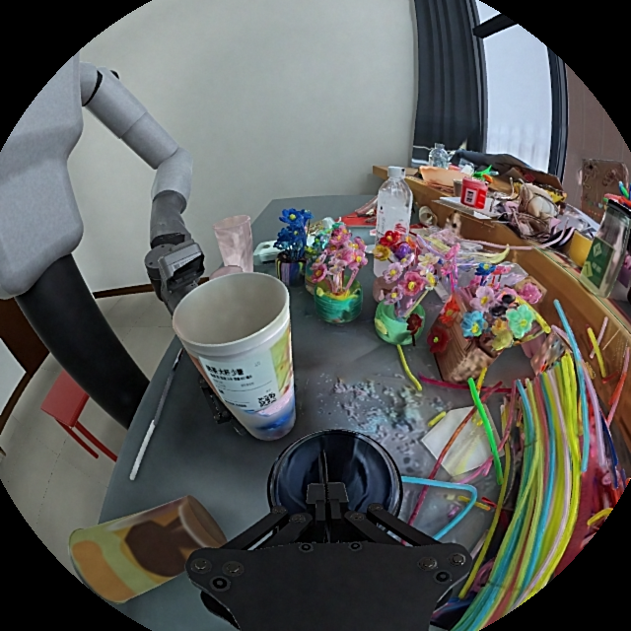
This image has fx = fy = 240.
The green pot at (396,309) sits 324 millimetres from the camera.
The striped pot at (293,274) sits 452 millimetres from the camera.
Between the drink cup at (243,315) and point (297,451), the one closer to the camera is point (297,451).
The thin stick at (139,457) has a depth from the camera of 207 millimetres.
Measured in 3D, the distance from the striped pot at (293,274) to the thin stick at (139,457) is 389 millimetres.
